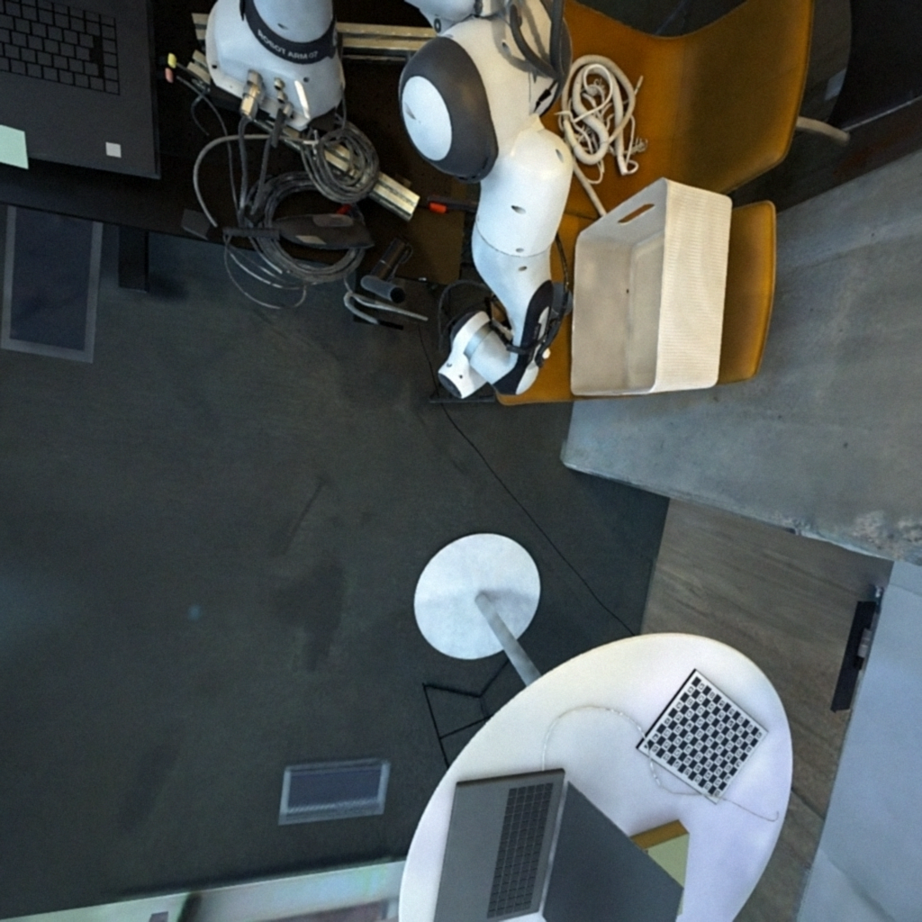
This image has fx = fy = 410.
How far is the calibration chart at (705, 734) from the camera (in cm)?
87.7
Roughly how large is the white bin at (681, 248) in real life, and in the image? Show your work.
Physical size ≈ 44.2 cm
Opposite edges: (644, 393), (656, 181)
Apparent size = √((656 − 644)² + (393 − 181)²) = 212 px
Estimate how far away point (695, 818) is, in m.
0.91
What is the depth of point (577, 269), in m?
0.99
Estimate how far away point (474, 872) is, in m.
0.75
